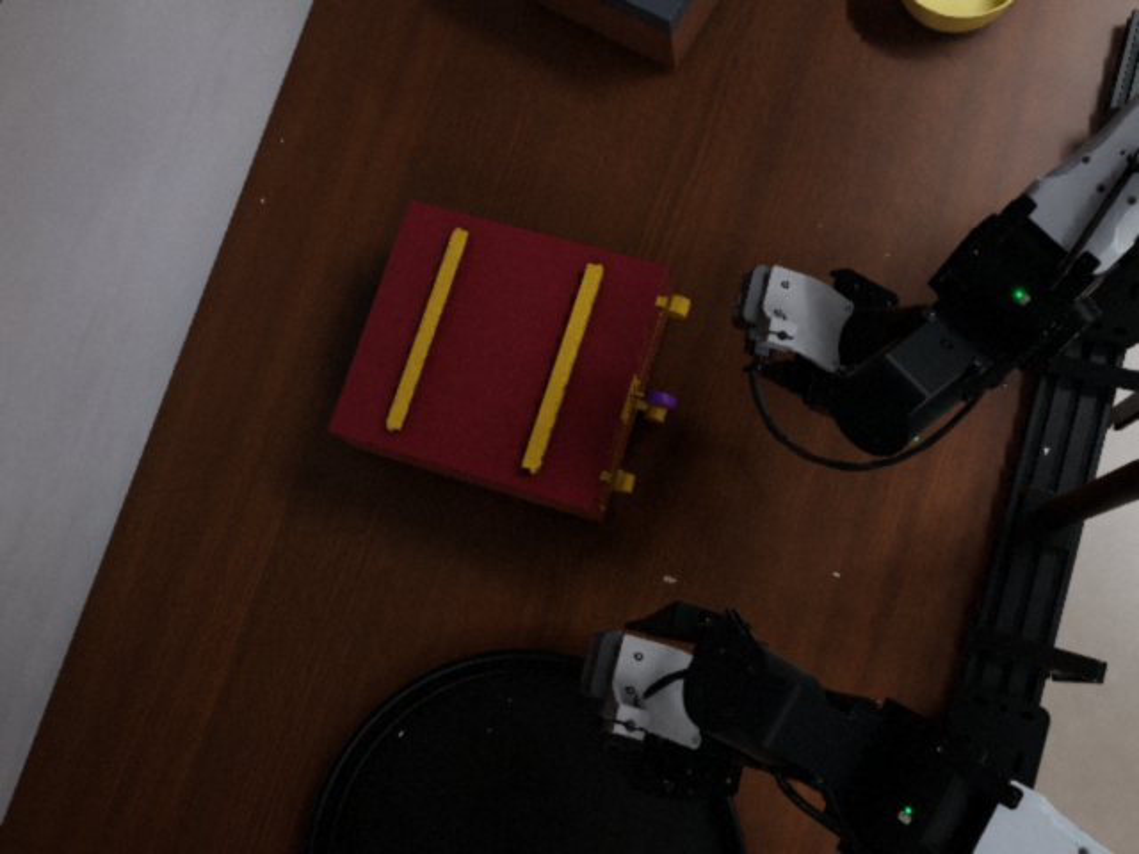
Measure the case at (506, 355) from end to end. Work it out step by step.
Actual size ~ 23.2 cm
Opposite edges: (368, 313), (629, 393)
Apparent size = sqrt((629 - 368)**2 + (393 - 313)**2) = 273 px
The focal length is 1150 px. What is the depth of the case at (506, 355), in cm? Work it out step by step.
Distance = focal length * actual size / apparent size = 1150 * 23.2 / 273 = 97.7 cm
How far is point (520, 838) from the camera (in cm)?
94.3
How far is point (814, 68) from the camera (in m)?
1.047
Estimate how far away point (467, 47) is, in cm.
110.2
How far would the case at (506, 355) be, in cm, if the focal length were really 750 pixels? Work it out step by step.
Distance = focal length * actual size / apparent size = 750 * 23.2 / 273 = 63.7 cm
